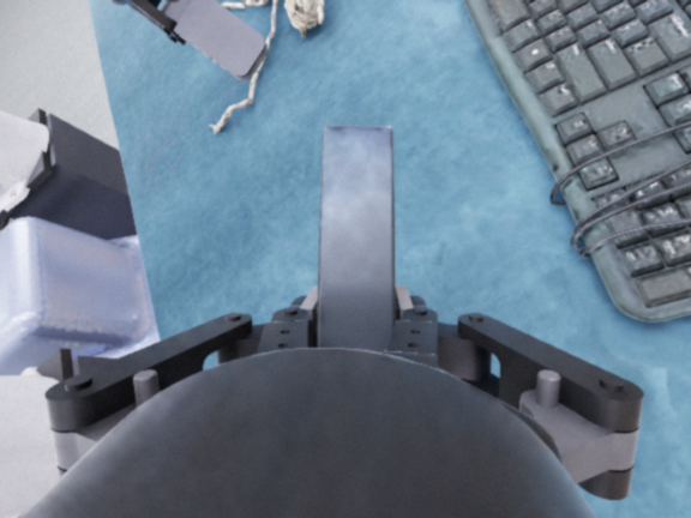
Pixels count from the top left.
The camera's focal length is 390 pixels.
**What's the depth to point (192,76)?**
Its depth is about 556 millimetres.

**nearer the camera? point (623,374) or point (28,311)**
Going with point (623,374).

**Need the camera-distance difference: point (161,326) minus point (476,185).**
By about 129 millimetres.

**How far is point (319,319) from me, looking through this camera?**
137 millimetres or so.

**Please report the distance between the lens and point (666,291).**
Estimated at 210 millimetres.

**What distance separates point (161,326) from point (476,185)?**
About 352 millimetres, straight-line.

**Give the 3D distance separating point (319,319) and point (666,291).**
That's roughly 204 millimetres.

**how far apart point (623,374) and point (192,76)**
Best guess: 593 millimetres.

